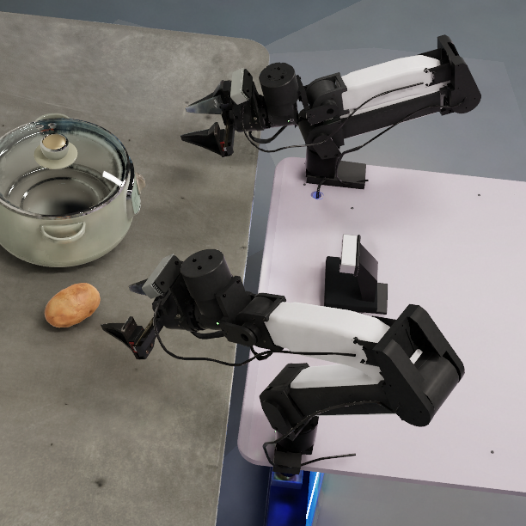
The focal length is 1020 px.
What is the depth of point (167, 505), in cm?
143.5
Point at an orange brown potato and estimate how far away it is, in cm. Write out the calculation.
Pixel: (69, 300)
Opposite edges: (45, 319), (98, 292)
Size in pixels = sqrt((98 - 45)^2 + (319 - 292)^2) = 59 px
True size: about 9.3 cm
Distance = focal length * true size / size in pixels = 1020 * 9.3 / 59 = 160.8 cm
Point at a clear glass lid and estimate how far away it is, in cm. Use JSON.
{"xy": [54, 179], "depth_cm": 162.2}
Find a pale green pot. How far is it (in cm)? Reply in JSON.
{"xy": [19, 231], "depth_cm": 163.2}
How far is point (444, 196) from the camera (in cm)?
188.9
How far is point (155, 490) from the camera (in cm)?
145.0
